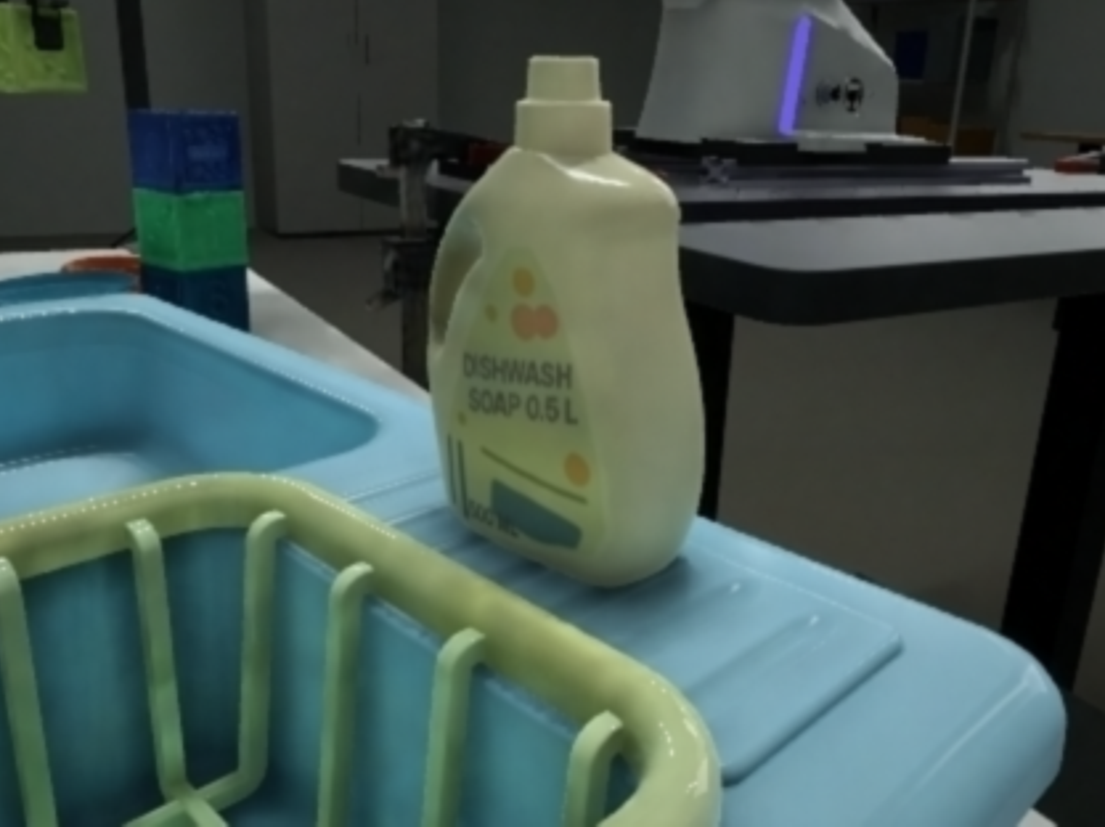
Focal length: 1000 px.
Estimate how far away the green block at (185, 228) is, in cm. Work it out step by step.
Physical size ≈ 7.5 cm
Edges: (138, 232), (245, 224)
Size in the image = √((245 - 138)² + (232 - 224)²) = 107 px
Distance = focal length × physical size / size in the image = 1000 × 7.5 / 107 = 70.1 cm
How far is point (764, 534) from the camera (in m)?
2.012
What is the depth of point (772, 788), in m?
0.136
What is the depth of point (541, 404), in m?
0.176
